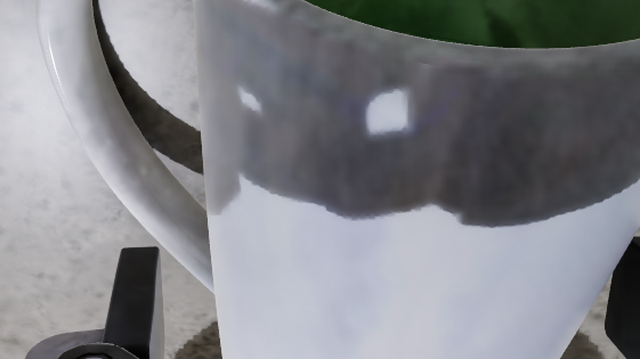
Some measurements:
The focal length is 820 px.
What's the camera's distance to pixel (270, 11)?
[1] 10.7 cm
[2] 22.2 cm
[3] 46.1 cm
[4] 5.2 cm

[1]

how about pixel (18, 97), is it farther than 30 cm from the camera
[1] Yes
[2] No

[2]

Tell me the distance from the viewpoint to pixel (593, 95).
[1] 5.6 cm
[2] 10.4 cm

[2]

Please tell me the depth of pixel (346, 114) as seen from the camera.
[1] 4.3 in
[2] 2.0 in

[1]

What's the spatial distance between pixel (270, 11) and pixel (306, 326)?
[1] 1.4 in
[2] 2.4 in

[2]

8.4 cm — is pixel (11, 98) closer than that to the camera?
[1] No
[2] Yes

[1]

